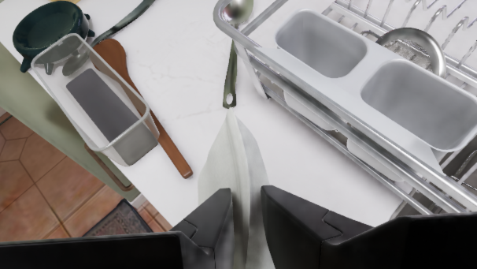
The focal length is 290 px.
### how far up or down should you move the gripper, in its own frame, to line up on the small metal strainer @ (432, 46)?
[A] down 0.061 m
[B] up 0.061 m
[B]

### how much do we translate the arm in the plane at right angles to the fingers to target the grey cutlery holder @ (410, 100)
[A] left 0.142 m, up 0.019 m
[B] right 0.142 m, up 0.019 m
[B]

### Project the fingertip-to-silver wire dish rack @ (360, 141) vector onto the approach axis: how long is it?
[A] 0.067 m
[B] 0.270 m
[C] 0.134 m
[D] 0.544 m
[C]

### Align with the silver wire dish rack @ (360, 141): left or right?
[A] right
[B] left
[A]

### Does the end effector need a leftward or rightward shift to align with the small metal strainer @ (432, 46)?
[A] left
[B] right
[B]

